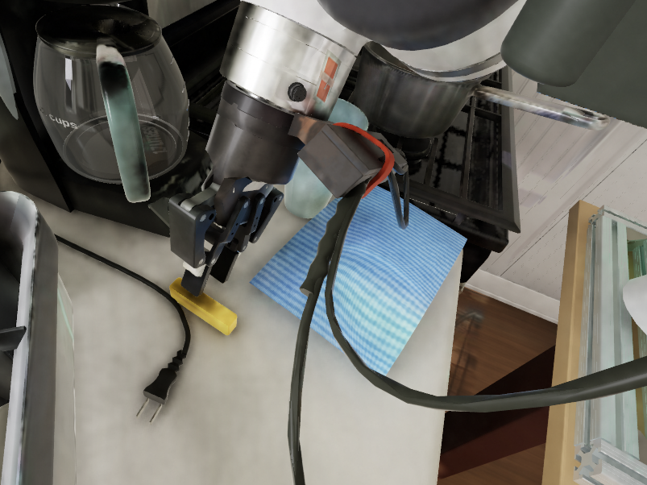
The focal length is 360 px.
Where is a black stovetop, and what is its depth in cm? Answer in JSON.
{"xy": [505, 213], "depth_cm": 47.4}
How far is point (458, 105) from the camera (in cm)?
51.6
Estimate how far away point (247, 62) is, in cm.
23.0
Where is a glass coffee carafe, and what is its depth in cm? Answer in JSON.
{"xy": [93, 56], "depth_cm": 30.8}
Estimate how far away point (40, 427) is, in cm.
16.7
